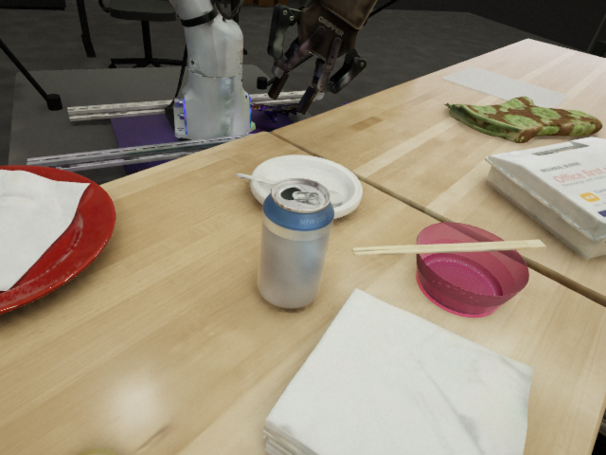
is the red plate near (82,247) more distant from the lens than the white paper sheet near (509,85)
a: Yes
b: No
b
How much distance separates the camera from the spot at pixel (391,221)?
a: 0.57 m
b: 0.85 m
a
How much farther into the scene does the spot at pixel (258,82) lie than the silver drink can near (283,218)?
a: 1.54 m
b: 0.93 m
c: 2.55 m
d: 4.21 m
b
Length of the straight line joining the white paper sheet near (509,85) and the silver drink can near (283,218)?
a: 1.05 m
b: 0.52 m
a
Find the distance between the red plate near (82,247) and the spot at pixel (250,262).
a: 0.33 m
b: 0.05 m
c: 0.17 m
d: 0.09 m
c
